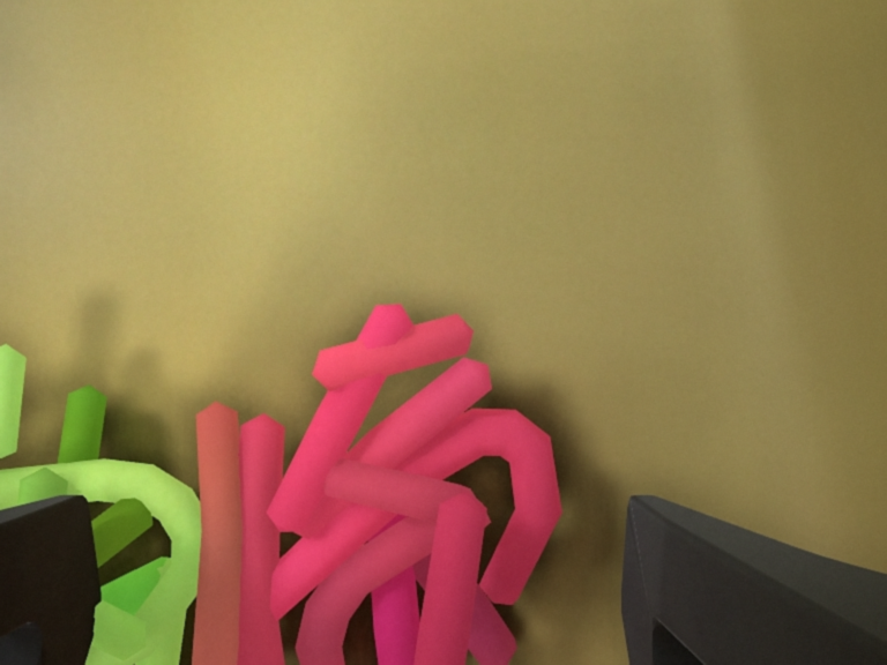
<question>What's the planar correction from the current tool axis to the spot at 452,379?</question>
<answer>Right 1.0 cm, up 1.7 cm</answer>
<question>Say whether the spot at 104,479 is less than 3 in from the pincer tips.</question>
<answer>Yes</answer>
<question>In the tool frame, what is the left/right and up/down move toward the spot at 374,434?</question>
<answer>Right 0.1 cm, up 1.1 cm</answer>
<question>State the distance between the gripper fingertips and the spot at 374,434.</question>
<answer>About 1.2 cm</answer>
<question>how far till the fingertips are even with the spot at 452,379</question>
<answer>About 0.6 cm</answer>
